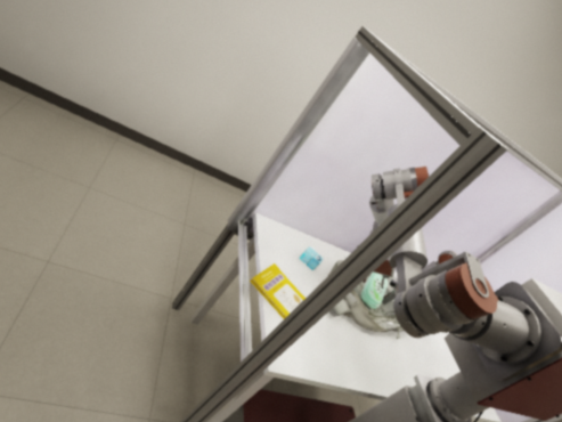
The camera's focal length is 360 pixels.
Which lies at a shorter distance from the camera: the yellow paperback book @ (286, 301) or the point at (234, 269)?
yellow paperback book @ (286, 301)
i need the depth for the point at (218, 269)
[centimetres] Just the number.
225
Camera-to-point at (357, 149) range? [centimetres] Just the number.
141
Tell me how far into the scene the point at (456, 204) sits, measured from the camera. [centimetres] Just the number.
164
I want to know how far the point at (216, 8) is from the camera. [centimetres] Just the number.
223
closer one? the point at (64, 156) / the point at (287, 240)
point at (287, 240)
How far apart, point to point, are the point at (234, 269) and the yellow paperback book @ (286, 301)? [centimetres] Just the number.
47
